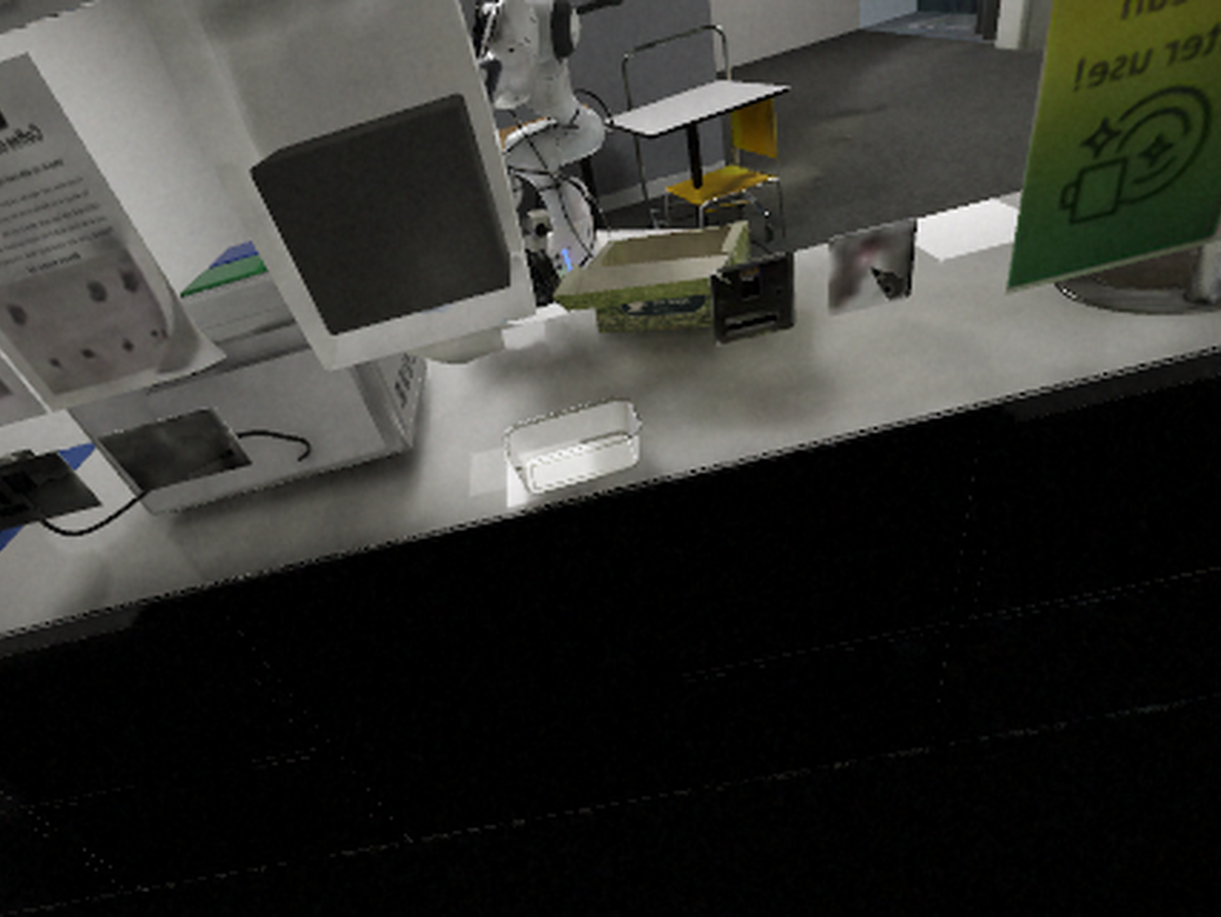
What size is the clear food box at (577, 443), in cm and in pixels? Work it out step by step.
Real size ≈ 18.3 cm
Endpoints: (507, 464), (641, 426)
Size in pixels = √((641 − 507)² + (464 − 426)²) = 139 px
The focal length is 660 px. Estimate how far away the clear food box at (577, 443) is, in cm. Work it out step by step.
Distance = focal length × real size ÷ size in pixels = 660 × 18.3 ÷ 139 = 86.9 cm
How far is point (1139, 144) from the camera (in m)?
0.618
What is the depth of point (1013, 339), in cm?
86.2
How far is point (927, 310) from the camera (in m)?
0.969
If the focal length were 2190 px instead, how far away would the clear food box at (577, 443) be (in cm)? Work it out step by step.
Distance = focal length × real size ÷ size in pixels = 2190 × 18.3 ÷ 139 = 288.3 cm
